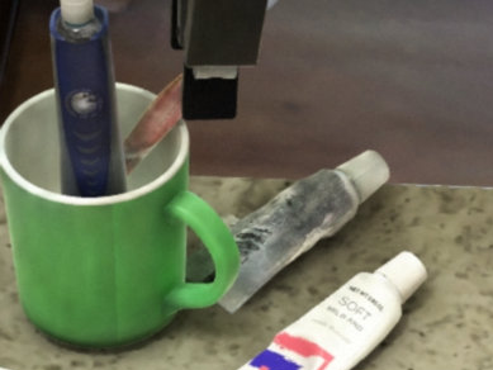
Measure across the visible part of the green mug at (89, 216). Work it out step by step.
Physical size ≈ 8.0 cm
Endpoints: (11, 250), (188, 175)
Apparent size = √((188 - 11)² + (250 - 175)²) = 192 px
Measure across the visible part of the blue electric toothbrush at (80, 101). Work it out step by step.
Physical size ≈ 2.3 cm
Endpoints: (55, 104), (116, 98)
Apparent size = √((116 - 55)² + (104 - 98)²) = 61 px
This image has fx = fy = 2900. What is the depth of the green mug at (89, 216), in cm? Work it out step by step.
Depth = focal length × physical size / apparent size = 2900 × 8.0 / 192 = 120.8 cm
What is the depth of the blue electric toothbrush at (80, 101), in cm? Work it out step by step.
Depth = focal length × physical size / apparent size = 2900 × 2.3 / 61 = 109.3 cm
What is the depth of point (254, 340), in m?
1.197
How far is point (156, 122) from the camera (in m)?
1.159
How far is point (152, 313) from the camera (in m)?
1.182
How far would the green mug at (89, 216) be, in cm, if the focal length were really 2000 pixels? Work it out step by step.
Depth = focal length × physical size / apparent size = 2000 × 8.0 / 192 = 83.3 cm
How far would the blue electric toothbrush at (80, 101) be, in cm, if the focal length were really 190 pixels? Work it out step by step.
Depth = focal length × physical size / apparent size = 190 × 2.3 / 61 = 7.2 cm
